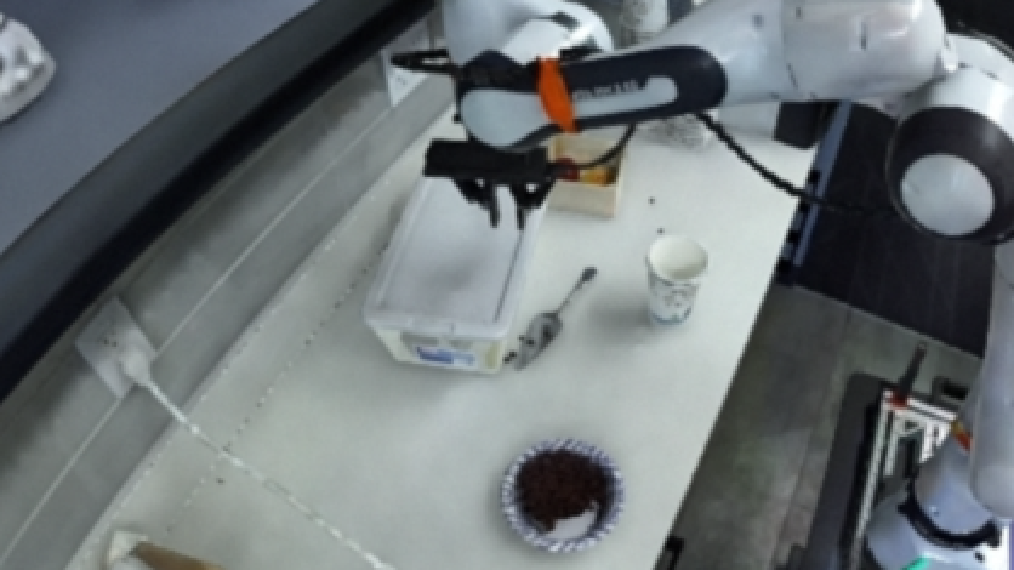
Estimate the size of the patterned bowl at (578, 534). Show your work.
Real size: about 15.2 cm
Edges: (500, 494), (625, 494)
Size in the image = 625 - 500 = 125 px
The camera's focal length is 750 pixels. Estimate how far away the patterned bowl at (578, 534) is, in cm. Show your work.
Depth = focal length * real size / size in the image = 750 * 15.2 / 125 = 91.2 cm
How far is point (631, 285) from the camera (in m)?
1.147
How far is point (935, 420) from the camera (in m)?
1.070
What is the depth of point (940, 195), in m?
0.466
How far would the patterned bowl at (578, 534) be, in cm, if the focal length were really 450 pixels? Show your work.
Depth = focal length * real size / size in the image = 450 * 15.2 / 125 = 54.7 cm
